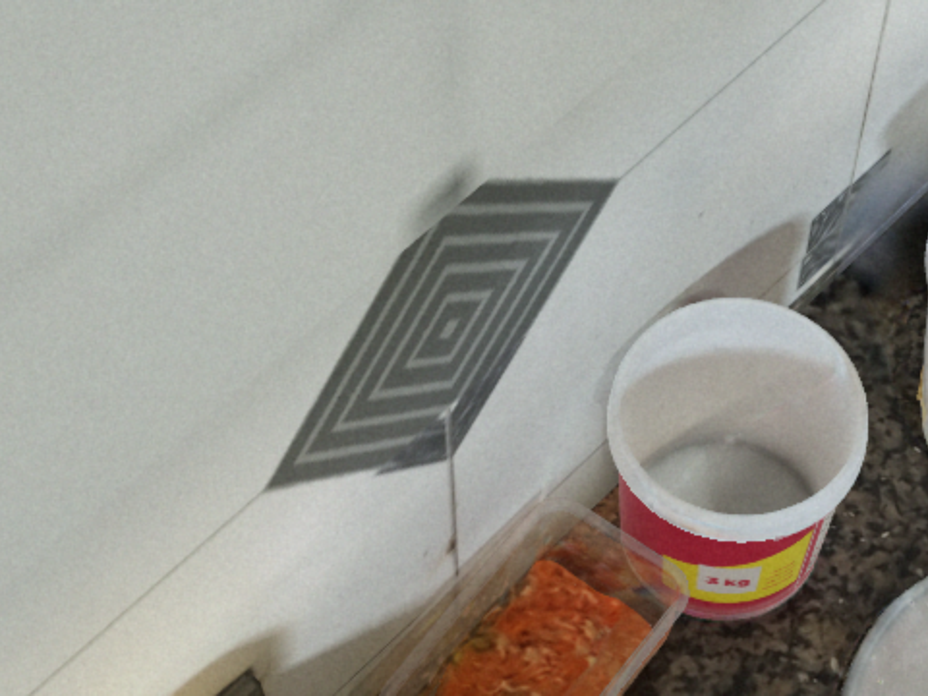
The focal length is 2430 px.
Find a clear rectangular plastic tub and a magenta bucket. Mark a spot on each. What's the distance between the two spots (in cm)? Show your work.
Clear rectangular plastic tub: at (608, 561), depth ≈ 177.7 cm
Magenta bucket: at (743, 457), depth ≈ 188.2 cm
Difference across the image ≈ 12.6 cm
Depth difference = 188.2 − 177.7 = 10.5 cm
Distance = √(difference across the image² + depth difference²) = √(12.6² + 10.5²) = 16.4 cm
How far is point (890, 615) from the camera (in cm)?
179.7
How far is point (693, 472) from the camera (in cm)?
187.3
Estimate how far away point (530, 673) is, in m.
1.746
